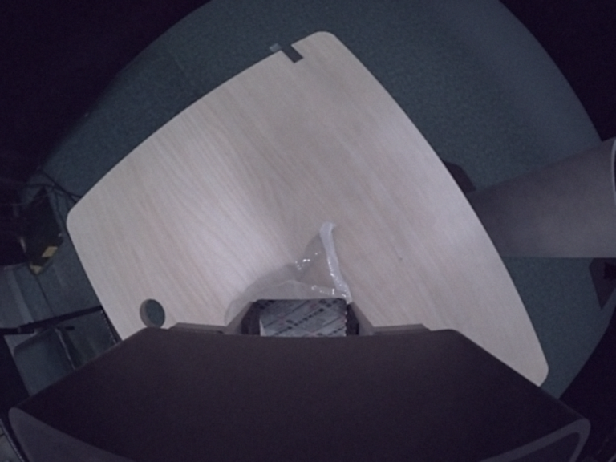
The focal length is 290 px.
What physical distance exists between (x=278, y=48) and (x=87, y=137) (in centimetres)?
118.1

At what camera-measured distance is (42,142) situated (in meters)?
0.990

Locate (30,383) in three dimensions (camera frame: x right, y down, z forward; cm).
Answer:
(-98.0, 54.0, 59.8)

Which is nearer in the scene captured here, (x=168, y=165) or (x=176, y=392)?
(x=176, y=392)

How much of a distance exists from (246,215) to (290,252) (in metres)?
0.083

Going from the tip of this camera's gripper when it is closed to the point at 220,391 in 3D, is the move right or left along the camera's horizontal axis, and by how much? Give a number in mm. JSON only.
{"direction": "left", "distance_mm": 18}

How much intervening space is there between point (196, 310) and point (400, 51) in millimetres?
1305

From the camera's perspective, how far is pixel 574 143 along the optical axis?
3.588 ft

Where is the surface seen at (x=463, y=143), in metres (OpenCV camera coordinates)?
(0.656, -0.371, 1.082)

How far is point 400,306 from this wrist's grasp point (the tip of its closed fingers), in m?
0.270

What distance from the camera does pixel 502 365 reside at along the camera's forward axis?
0.069 m

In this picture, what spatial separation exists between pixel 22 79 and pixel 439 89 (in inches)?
69.93

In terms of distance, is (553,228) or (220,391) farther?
(553,228)

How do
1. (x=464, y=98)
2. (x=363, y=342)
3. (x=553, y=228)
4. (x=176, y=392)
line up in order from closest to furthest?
(x=176, y=392) → (x=363, y=342) → (x=553, y=228) → (x=464, y=98)

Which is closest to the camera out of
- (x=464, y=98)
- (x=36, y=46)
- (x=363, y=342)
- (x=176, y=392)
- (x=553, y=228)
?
(x=176, y=392)

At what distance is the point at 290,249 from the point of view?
416 mm

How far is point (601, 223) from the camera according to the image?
0.830 ft

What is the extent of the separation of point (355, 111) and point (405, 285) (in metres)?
0.278

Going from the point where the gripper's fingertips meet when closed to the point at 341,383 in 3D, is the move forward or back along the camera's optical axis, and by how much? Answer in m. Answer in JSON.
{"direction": "back", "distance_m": 0.116}

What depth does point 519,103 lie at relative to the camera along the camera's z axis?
1.103m

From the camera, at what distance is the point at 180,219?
41.8 cm

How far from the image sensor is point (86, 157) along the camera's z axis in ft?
3.532

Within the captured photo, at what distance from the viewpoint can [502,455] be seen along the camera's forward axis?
0.114 ft

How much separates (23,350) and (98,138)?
0.974m

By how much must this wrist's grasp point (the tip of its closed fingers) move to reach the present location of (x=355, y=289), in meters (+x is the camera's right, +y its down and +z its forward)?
(0.073, 0.026, 0.225)

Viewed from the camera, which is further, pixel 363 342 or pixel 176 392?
pixel 363 342

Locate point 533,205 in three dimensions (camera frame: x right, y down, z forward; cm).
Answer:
(38.4, -4.3, 39.5)
